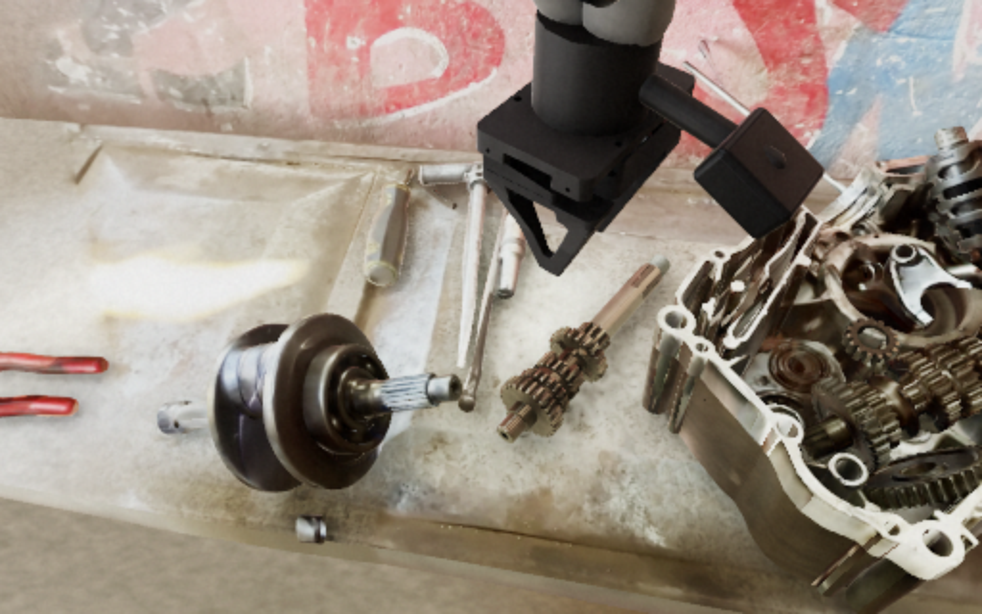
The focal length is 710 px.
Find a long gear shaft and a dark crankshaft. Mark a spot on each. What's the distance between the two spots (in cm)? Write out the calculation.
Long gear shaft: pixel (555, 377), depth: about 50.6 cm
Dark crankshaft: pixel (277, 400), depth: about 43.0 cm
Difference in the image plane: about 17.4 cm
Depth difference = 50.6 - 43.0 = 7.6 cm
Straight-line distance = sqrt(difference in the image plane^2 + depth difference^2) = sqrt(17.4^2 + 7.6^2) = 19.0 cm
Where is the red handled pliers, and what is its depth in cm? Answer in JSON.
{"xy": [77, 367], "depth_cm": 56.6}
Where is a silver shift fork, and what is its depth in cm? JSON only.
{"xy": [938, 269], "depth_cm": 49.7}
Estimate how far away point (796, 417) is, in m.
0.480
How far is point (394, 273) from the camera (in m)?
0.609
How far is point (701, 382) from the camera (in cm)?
44.0
